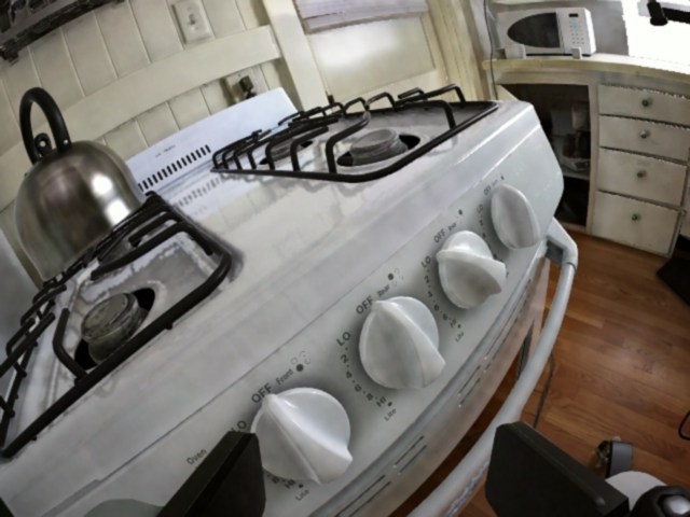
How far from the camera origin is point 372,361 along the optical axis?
152mm

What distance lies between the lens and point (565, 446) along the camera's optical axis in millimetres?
667

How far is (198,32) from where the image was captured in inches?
21.63

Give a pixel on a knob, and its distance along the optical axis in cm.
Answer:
(320, 430), 13.3 cm

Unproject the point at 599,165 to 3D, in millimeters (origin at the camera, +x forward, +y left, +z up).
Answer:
(1082, -1184, 433)

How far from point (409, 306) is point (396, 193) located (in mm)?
68

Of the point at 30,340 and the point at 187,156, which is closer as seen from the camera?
the point at 30,340

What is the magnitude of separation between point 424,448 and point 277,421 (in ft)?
0.554

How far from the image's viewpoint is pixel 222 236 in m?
0.219

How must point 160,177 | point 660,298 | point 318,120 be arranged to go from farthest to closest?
point 660,298
point 160,177
point 318,120

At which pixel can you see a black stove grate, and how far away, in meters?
(154, 200), 0.361 meters

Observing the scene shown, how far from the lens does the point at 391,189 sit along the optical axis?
7.47 inches

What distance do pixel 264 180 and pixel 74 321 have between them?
27.7cm

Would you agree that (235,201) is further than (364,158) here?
No

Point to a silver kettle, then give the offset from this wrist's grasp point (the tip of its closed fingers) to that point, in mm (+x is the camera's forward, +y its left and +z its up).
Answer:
(69,219), offset (184, 302, 89)

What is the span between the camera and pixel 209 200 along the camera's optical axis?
1.077 feet

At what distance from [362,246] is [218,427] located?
0.119 m

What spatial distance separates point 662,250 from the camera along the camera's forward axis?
98.8cm

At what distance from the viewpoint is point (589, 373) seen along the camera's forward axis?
0.813 m

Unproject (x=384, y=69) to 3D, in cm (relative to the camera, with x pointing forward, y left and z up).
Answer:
(107.1, -15.3, 73.8)
